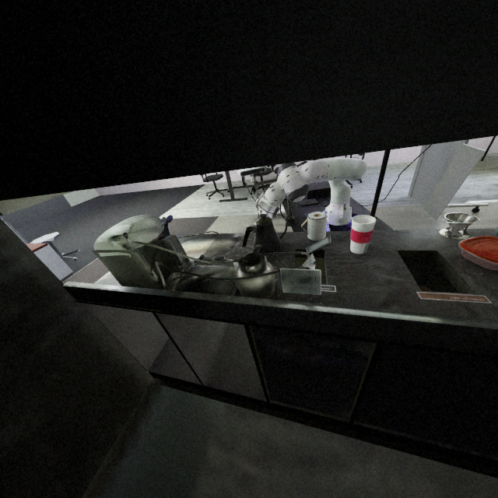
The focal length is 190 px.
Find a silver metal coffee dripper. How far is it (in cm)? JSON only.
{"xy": [464, 219], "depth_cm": 85.5}
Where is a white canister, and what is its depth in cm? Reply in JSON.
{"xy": [313, 229], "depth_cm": 98.5}
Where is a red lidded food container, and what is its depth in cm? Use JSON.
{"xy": [466, 253], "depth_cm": 73.0}
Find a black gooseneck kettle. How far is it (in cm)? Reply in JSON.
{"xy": [269, 243], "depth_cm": 95.5}
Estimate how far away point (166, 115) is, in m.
0.35
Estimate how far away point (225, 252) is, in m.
1.07
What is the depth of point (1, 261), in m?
0.72
